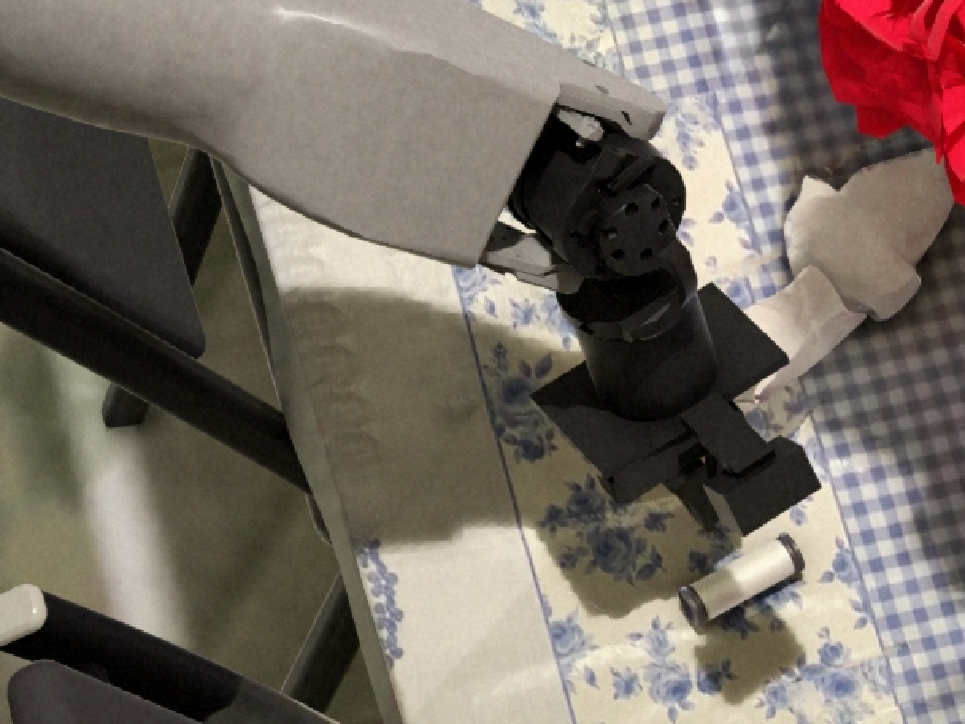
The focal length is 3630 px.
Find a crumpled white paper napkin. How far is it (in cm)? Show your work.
Pixel: (873, 237)
Edge pixels: (785, 249), (906, 303)
Apparent size = √((906 − 785)² + (303 − 249)²) = 133 px
True size ≈ 6.7 cm
Depth = focal length × true size / apparent size = 3630 × 6.7 / 133 = 182.9 cm
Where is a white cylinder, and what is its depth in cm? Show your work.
Pixel: (781, 558)
Edge pixels: (685, 610), (798, 548)
Apparent size = √((798 − 685)² + (610 − 548)²) = 129 px
True size ≈ 6.1 cm
Depth = focal length × true size / apparent size = 3630 × 6.1 / 129 = 171.7 cm
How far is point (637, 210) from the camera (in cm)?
152.8
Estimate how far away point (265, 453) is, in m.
1.97
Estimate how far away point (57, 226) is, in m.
1.79
